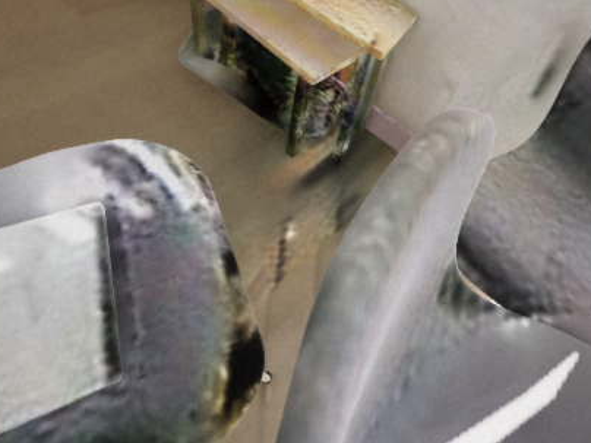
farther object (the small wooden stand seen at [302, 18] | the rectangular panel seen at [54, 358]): The small wooden stand
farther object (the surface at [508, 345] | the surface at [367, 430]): The surface at [508, 345]
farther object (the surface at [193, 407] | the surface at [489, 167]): The surface at [489, 167]
